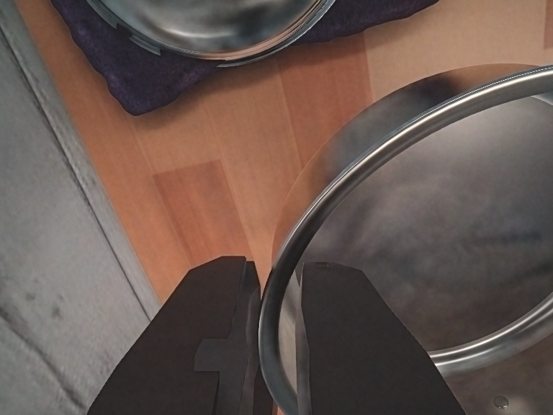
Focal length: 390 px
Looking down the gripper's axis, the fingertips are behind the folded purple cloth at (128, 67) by 7.0 cm.
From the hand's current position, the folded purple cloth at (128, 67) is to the left.
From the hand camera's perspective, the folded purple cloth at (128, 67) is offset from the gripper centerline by 3.5 cm up.
